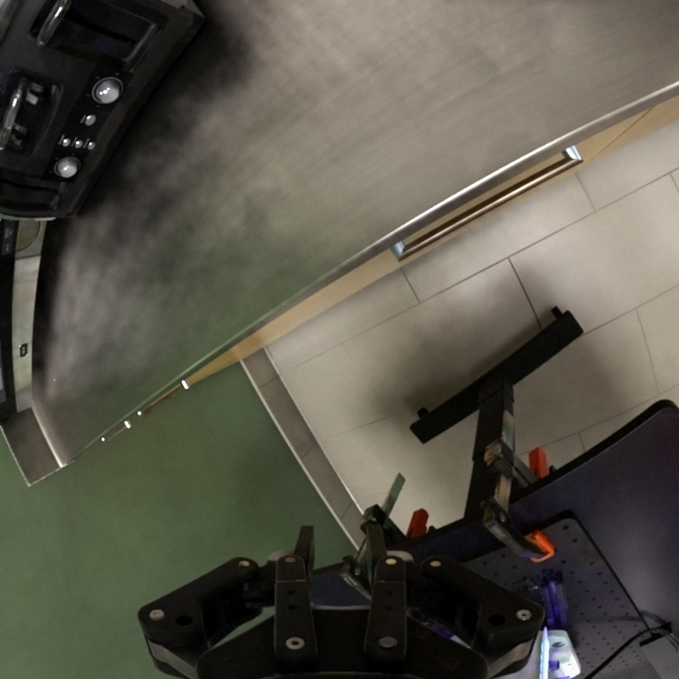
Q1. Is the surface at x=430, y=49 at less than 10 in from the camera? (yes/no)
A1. Yes.

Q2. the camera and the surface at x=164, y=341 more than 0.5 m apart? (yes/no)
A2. No.

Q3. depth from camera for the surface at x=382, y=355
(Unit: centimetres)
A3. That's 115.4 cm.

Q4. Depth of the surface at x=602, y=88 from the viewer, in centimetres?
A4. 11.1 cm or so.

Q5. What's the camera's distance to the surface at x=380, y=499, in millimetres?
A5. About 1319 mm.

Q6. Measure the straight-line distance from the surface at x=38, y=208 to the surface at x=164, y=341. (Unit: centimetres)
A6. 21.4 cm or so.

